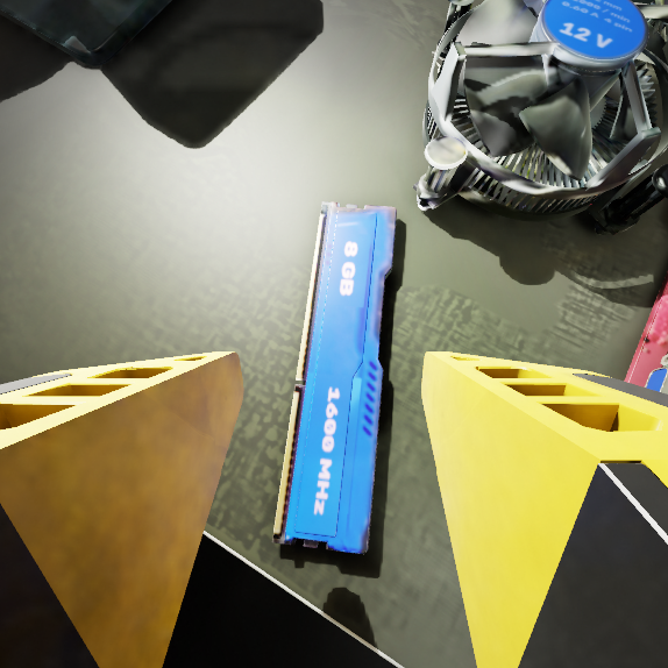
> Q: lateral offset of the blue ram stick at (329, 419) from the end effector's fingertips.
Left by 0.3 cm.
> Which one is less far from the gripper tips: the cpu cooler fan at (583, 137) or point (374, 443)?
Point (374, 443).
> Teleop question: on the wrist feed, do I drive up or down to aim at the blue ram stick?
Down.
> Which direction and how far sideways to align the fingertips with point (165, 0)?
Left by 9.6 cm.
> remaining TCP advance to the blue ram stick?
2.1 cm.
> From the wrist camera, does point (640, 193) show up left or right of the gripper?
Right.
